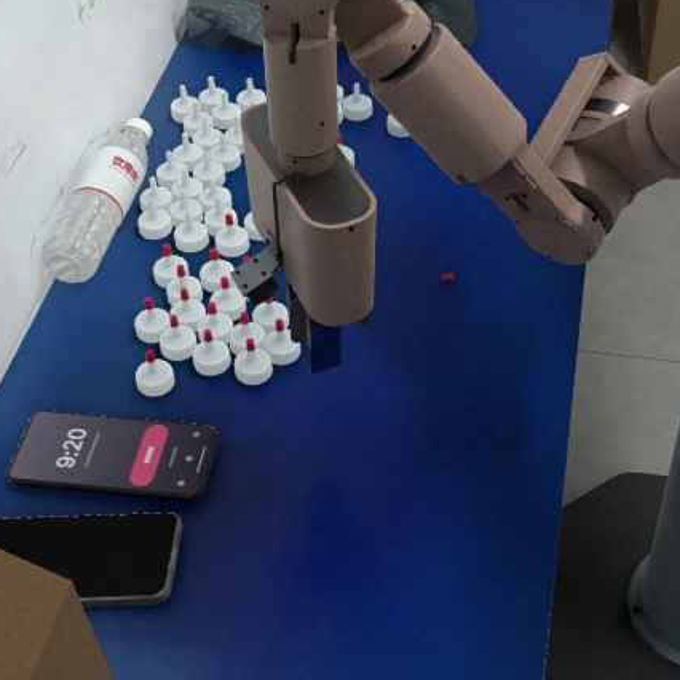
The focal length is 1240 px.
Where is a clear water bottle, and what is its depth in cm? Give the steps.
Location: (61, 257)
Edge pixels: (73, 190), (124, 217)
Size in the image = √((124 − 73)² + (217 − 190)²) = 58 px
Real size ≈ 5.5 cm
Distance from the camera = focal length × real size ÷ size in the image = 1240 × 5.5 ÷ 58 = 117.6 cm
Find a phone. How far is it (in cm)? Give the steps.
Location: (83, 441)
Edge pixels: (17, 447), (210, 465)
Size in the image = √((210 − 17)² + (465 − 447)²) = 194 px
Real size ≈ 16.6 cm
Distance from the camera = focal length × real size ÷ size in the image = 1240 × 16.6 ÷ 194 = 106.1 cm
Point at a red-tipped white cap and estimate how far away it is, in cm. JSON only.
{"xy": [260, 359], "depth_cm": 110.1}
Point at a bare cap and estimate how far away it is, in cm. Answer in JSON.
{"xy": [185, 232], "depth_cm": 122.7}
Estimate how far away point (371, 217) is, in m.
0.819
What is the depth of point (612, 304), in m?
2.177
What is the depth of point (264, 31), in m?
0.782
